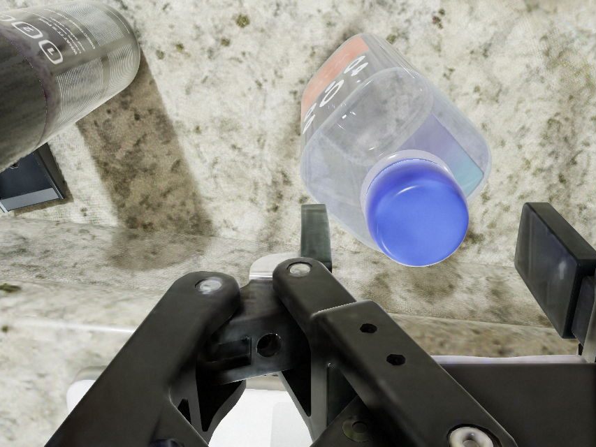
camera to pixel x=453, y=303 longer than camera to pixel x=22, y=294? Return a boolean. True
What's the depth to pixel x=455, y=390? 8.0 cm
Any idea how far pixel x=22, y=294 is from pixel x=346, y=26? 21.4 cm
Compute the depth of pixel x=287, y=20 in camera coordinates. 31.2 cm
